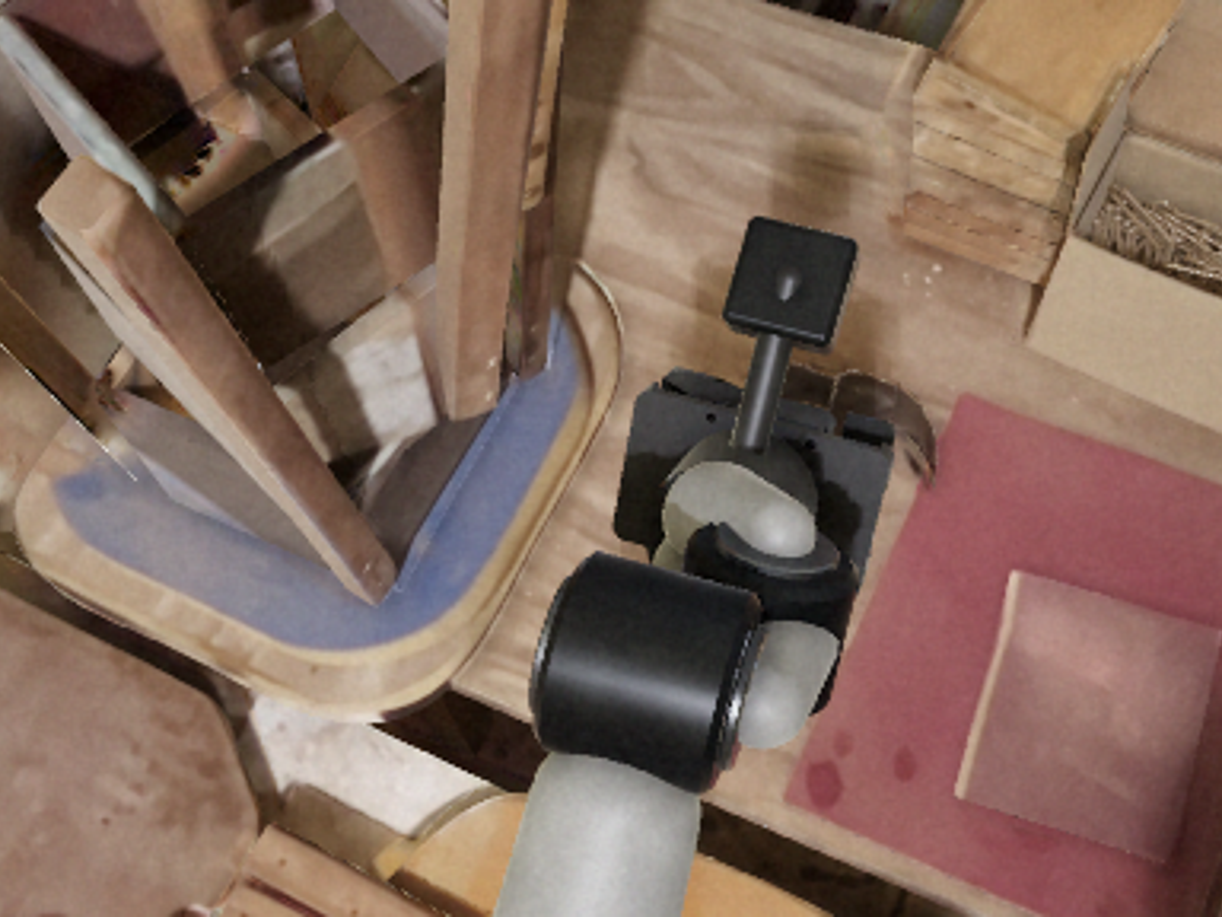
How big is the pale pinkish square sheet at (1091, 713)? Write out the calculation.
Actual size ≈ 13.6 cm
Edge pixels: (1061, 830), (1122, 598)
Apparent size = √((1122 - 1061)² + (830 - 598)²) = 240 px
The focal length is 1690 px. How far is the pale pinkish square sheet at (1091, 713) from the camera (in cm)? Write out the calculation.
Depth = focal length · actual size / apparent size = 1690 · 13.6 / 240 = 95.8 cm
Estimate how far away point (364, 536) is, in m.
0.882
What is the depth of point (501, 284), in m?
0.728
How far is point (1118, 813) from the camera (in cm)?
89.3
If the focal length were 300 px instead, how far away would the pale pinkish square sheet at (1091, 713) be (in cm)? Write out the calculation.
Depth = focal length · actual size / apparent size = 300 · 13.6 / 240 = 17.0 cm
